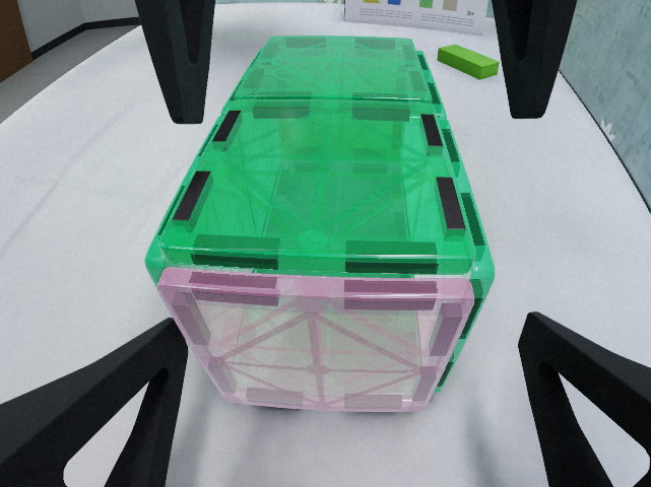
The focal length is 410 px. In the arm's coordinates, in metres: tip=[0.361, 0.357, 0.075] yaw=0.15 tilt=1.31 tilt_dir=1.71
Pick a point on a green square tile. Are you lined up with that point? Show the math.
Green square tile: pixel (307, 209)
Spot straight below the gripper: (351, 397)
Offset right in the picture ≈ -0.012 m
Offset up in the picture ≈ 0.017 m
Picture right, in the arm's axes = (cos(yaw), sin(yaw)) = (cos(0.15), sin(0.15)) = (0.989, 0.149)
Picture up, in the arm's axes = (-sin(yaw), cos(yaw)) = (-0.149, 0.989)
Move = offset right * picture right + offset up * picture up = -0.012 * (0.989, 0.149) + 0.017 * (-0.149, 0.989) = (-0.014, 0.015) m
New position = tip + move = (0.361, 0.357) + (-0.014, 0.015) = (0.347, 0.372) m
Distance to move = sqrt((-0.014)^2 + 0.015^2) = 0.021 m
Lined up (within 0.02 m)? 0.021 >= 0.02, so no
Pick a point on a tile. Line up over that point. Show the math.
Tile: pixel (383, 74)
Spot straight below the gripper: (351, 397)
Offset right in the picture ≈ 0.014 m
Offset up in the picture ≈ 0.097 m
Picture right, in the arm's axes = (cos(yaw), sin(yaw)) = (cos(0.15), sin(0.15)) = (0.989, 0.149)
Picture up, in the arm's axes = (-sin(yaw), cos(yaw)) = (-0.149, 0.989)
Move = offset right * picture right + offset up * picture up = 0.014 * (0.989, 0.149) + 0.097 * (-0.149, 0.989) = (-0.001, 0.098) m
New position = tip + move = (0.361, 0.357) + (-0.001, 0.098) = (0.360, 0.455) m
Distance to move = sqrt((-0.001)^2 + 0.098^2) = 0.098 m
Lined up before moving (within 0.02 m)? 0.098 >= 0.02, so no
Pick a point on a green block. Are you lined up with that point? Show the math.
Green block: pixel (470, 58)
Spot straight below the gripper: (351, 397)
Offset right in the picture ≈ 0.125 m
Offset up in the picture ≈ 0.317 m
Picture right, in the arm's axes = (cos(yaw), sin(yaw)) = (cos(0.15), sin(0.15)) = (0.989, 0.149)
Picture up, in the arm's axes = (-sin(yaw), cos(yaw)) = (-0.149, 0.989)
Move = offset right * picture right + offset up * picture up = 0.125 * (0.989, 0.149) + 0.317 * (-0.149, 0.989) = (0.076, 0.332) m
New position = tip + move = (0.361, 0.357) + (0.076, 0.332) = (0.437, 0.689) m
Distance to move = sqrt(0.076^2 + 0.332^2) = 0.341 m
Lined up (within 0.02 m)? 0.341 >= 0.02, so no
